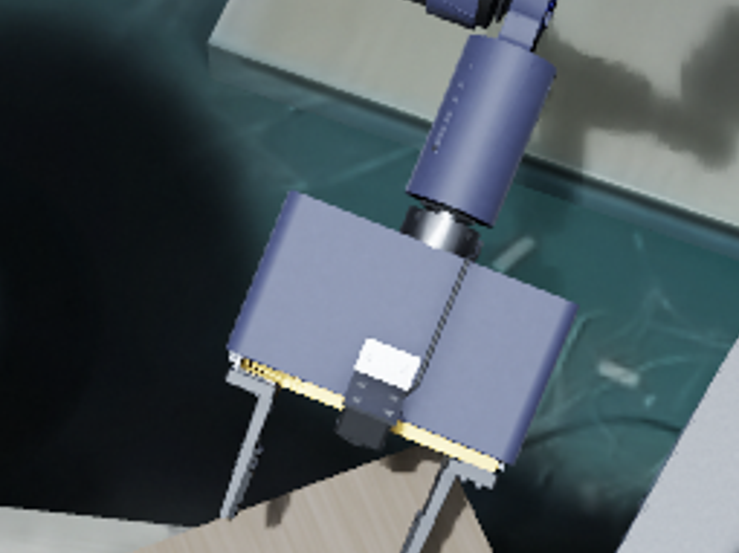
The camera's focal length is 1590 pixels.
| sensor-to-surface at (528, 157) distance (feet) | 6.5 |
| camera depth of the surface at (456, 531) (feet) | 3.0 |
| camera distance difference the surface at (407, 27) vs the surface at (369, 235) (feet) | 4.2 |
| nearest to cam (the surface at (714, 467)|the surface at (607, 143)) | surface at (714, 467) |
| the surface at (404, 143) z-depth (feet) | 6.7 |
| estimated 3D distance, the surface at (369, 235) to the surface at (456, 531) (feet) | 0.8 |
